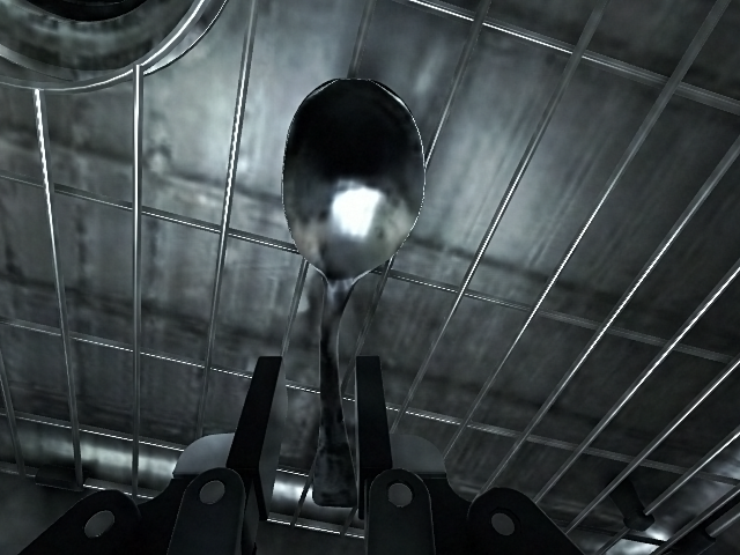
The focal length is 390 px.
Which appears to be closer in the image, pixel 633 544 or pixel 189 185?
pixel 189 185

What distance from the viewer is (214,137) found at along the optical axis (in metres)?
0.136

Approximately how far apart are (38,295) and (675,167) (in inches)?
9.66

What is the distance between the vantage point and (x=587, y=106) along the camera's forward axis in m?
0.130

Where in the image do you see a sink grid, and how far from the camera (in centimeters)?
[697,535], 21.2 centimeters

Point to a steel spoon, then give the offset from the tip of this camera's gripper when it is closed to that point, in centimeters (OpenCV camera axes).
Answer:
(353, 171), offset (1.1, -6.2, -1.0)

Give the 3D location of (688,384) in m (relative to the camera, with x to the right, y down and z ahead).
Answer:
(0.138, 0.047, 0.181)

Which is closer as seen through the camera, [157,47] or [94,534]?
[94,534]

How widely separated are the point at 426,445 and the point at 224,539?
0.151 ft

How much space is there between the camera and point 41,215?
14.3 cm

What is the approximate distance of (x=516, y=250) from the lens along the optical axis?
153 mm

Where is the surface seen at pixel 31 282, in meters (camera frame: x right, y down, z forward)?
(-0.140, 0.002, 0.153)

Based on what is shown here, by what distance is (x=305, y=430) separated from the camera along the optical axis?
192mm

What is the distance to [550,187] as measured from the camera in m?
0.142

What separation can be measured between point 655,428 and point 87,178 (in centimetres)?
26.8

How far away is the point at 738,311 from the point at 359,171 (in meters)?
0.161

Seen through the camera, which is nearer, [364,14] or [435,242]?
[364,14]

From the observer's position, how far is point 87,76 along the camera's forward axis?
0.126 m

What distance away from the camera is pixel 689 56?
103 millimetres
